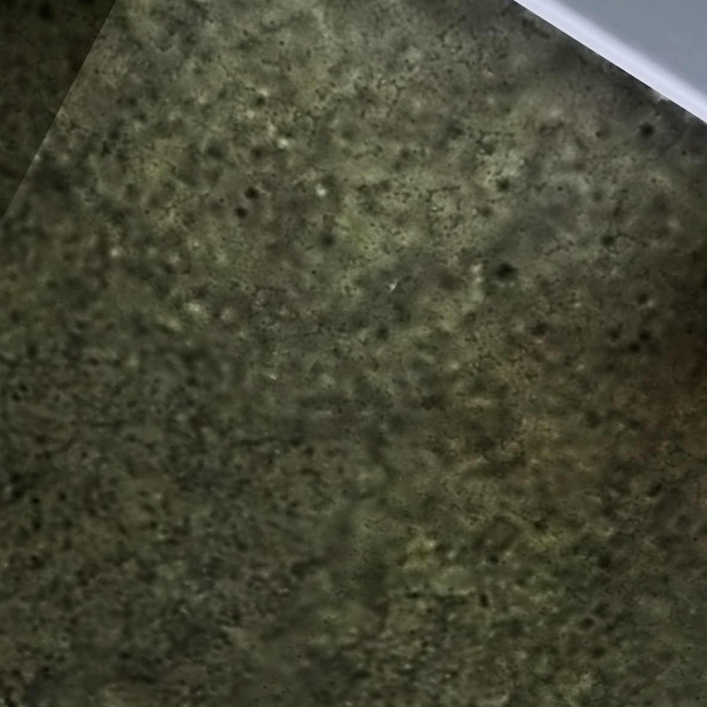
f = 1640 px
How much distance separates the camera from the spot at pixel x=666, y=486?
~842 mm
How much distance separates the camera from the spot at pixel x=565, y=553?
~871 mm
How much distance separates the camera from the spot at pixel x=575, y=460?
~844 mm
How much distance separates the camera from the spot at pixel x=149, y=213?
~815 mm
How much distance separates the camera from the spot at pixel x=205, y=497?
~889 mm
How much distance separates the camera from the spot at pixel x=19, y=320?
~855 mm
depth of the spot at pixel x=533, y=595
~886 mm
